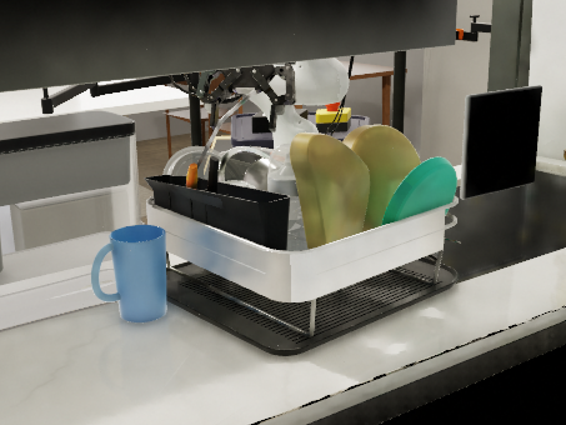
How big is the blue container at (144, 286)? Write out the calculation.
Physical span ≈ 13.0 cm
Edges: (128, 226), (128, 320)
Apparent span = 320 - 226 = 94 px
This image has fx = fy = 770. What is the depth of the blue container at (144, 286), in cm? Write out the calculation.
Distance = focal length * physical span / apparent span = 770 * 13.0 / 94 = 106.5 cm
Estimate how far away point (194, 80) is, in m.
2.162
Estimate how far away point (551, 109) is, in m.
1.801
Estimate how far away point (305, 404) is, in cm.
82.2
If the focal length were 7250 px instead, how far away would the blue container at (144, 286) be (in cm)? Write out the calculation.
Distance = focal length * physical span / apparent span = 7250 * 13.0 / 94 = 1002.7 cm
